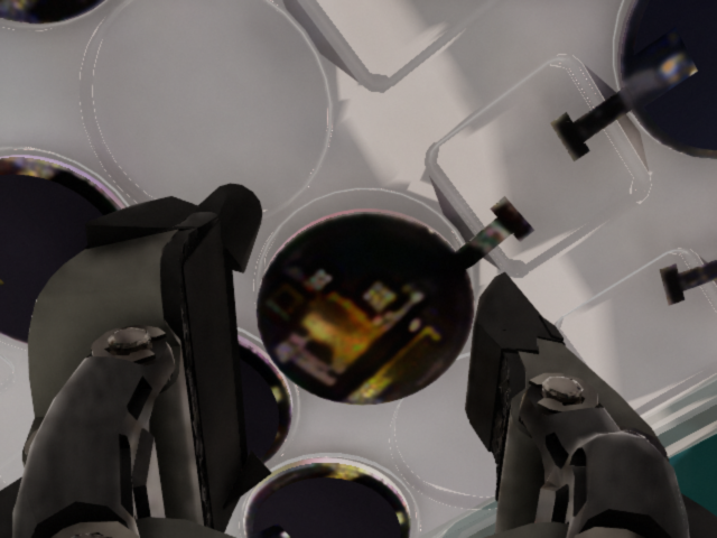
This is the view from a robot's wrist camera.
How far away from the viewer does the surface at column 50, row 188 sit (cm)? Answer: 13.1 centimeters
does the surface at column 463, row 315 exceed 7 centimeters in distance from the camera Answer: yes
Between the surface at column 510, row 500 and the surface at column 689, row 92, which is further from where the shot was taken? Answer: the surface at column 689, row 92
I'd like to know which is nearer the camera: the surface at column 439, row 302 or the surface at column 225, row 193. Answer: the surface at column 225, row 193
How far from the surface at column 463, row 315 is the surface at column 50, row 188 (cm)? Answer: 8.9 centimeters
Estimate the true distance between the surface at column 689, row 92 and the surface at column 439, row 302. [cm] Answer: 6.3 centimeters
